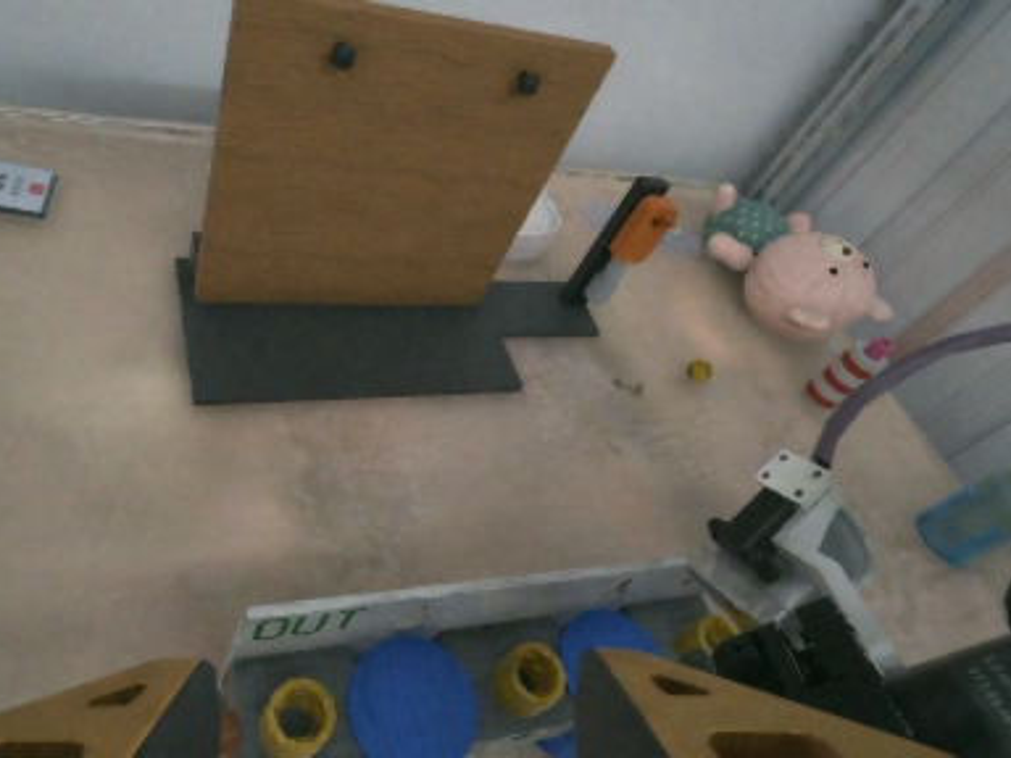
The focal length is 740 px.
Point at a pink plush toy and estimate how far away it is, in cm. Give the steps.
Position in the image: (809, 267)
Endpoints: (706, 215), (858, 320)
Apparent size = √((858 − 706)² + (320 − 215)²) = 185 px
Real size ≈ 17.6 cm
Distance from the camera = focal length × real size / apparent size = 740 × 17.6 / 185 = 70.4 cm
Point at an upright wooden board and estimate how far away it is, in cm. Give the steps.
Position in the image: (364, 222)
Endpoints: (421, 10), (421, 397)
Apparent size = 397 − 10 = 387 px
Real size ≈ 25.8 cm
Distance from the camera = focal length × real size / apparent size = 740 × 25.8 / 387 = 49.3 cm
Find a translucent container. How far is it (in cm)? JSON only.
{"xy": [1001, 506], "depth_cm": 56.9}
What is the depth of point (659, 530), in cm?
54.4
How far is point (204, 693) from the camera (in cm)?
8.7
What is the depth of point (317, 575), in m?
0.442
